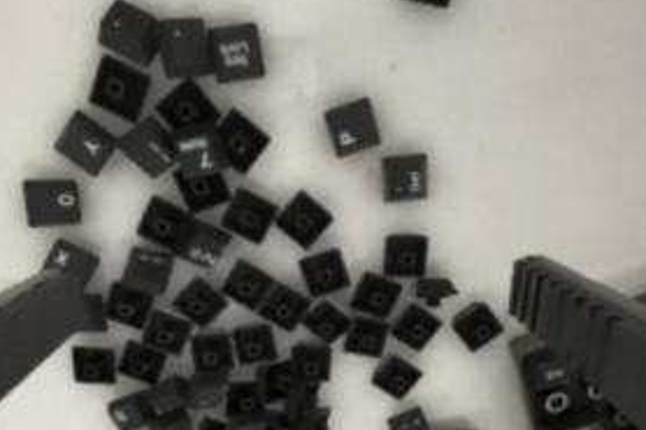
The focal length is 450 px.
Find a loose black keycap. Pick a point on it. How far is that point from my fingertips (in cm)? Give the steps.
Where the fingertips would meet: at (301, 290), depth ≈ 9.7 cm
Loose black keycap: at (354, 138), depth ≈ 17.0 cm
Forward = object depth − fingertip depth = 17.0 − 9.7 = 7.3 cm
Right of the fingertips ≈ 1.6 cm
Down from the fingertips ≈ -5.6 cm
Straight-line distance = √(forward² + right² + down²) = √(7.3² + 1.6² + (-5.6)²) = 9.3 cm
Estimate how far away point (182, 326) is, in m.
0.20
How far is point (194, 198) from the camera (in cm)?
18.3
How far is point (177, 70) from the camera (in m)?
0.16
